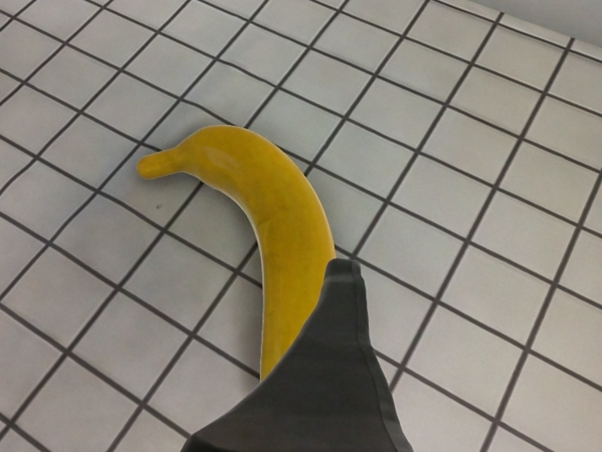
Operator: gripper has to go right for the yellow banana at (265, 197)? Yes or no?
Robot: No
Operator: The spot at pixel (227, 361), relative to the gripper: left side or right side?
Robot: Left
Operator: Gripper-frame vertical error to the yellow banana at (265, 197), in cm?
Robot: 4.7 cm down
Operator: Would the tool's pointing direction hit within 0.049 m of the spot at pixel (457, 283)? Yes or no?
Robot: No
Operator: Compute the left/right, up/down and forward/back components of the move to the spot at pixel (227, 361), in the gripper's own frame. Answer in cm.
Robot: 7.7 cm left / 11.9 cm down / 13.4 cm forward
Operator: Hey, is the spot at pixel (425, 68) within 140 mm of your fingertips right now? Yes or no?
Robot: No
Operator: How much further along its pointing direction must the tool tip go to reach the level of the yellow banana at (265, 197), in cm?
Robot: Approx. 16.9 cm
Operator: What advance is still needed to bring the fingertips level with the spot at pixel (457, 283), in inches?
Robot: Approx. 6.6 in
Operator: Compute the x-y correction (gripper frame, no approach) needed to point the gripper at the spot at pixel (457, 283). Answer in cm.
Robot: 3.8 cm right / 9.3 cm down
